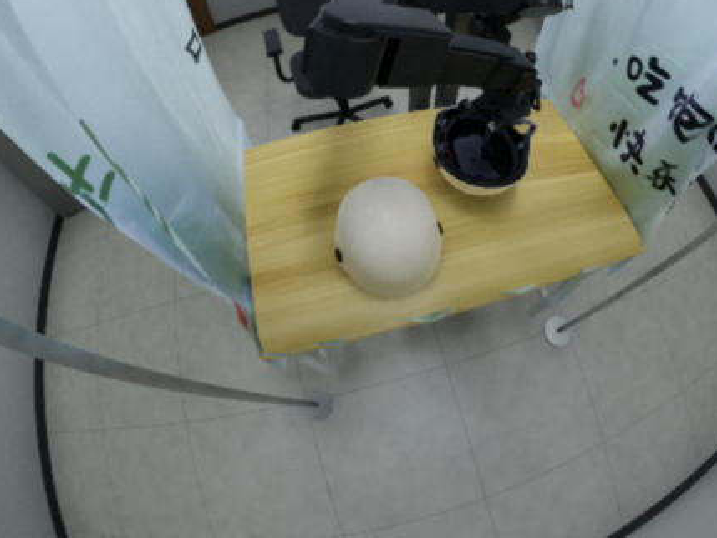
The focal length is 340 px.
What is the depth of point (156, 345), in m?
1.38
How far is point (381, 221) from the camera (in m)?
0.61
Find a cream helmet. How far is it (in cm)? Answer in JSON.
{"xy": [381, 221], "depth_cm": 61.1}
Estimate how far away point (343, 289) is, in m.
0.71
